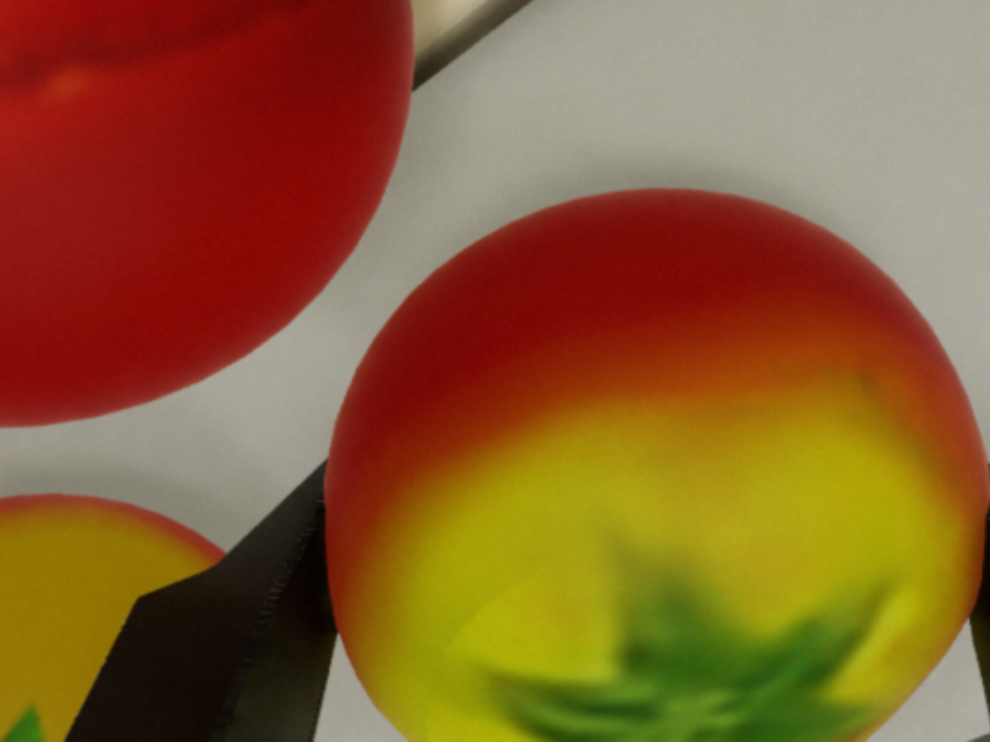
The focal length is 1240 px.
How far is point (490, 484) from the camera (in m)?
0.108
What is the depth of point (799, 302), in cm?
11.6
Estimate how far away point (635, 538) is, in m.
0.107
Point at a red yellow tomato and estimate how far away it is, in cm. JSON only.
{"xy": [687, 443], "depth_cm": 10.7}
